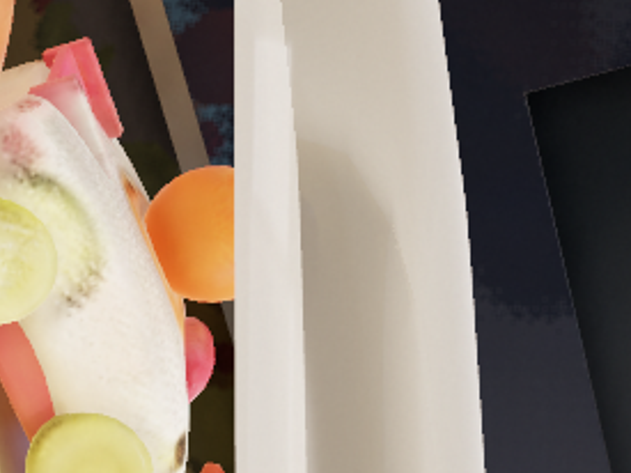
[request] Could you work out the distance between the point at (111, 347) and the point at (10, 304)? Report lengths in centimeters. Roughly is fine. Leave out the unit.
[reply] 2
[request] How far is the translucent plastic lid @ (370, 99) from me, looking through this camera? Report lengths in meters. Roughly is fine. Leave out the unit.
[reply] 0.09
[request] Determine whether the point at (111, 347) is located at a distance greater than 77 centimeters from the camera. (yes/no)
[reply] No
